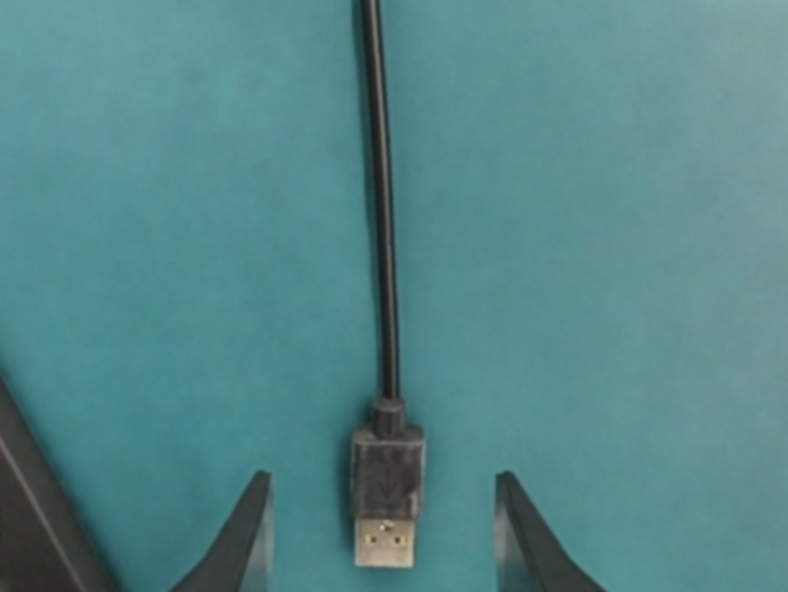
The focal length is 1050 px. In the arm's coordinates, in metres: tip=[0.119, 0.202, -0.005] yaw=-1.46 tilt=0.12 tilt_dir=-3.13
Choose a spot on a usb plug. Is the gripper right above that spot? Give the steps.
Usb plug: pixel (377, 532)
Where the gripper would land: (384, 439)
Gap right in the picture ≈ -0.001 m
Gap up in the picture ≈ -0.022 m
Picture right, in the arm's axes = (cos(yaw), sin(yaw)) = (cos(-1.46), sin(-1.46)) = (0.111, -0.994)
Picture up, in the arm's axes = (-sin(yaw), cos(yaw)) = (0.994, 0.111)
Move = gap right × picture right + gap up × picture up = -0.001 × (0.111, -0.994) + (-0.022) × (0.994, 0.111) = (-0.022, -0.001) m
Goal = tip + move = (0.119, 0.202) + (-0.022, -0.001) = (0.097, 0.201) m
Length of the move = √((-0.022)² + (-0.001)²) = 0.022 m
Lined up (within 0.02 m)? 0.022 ≥ 0.02, so no
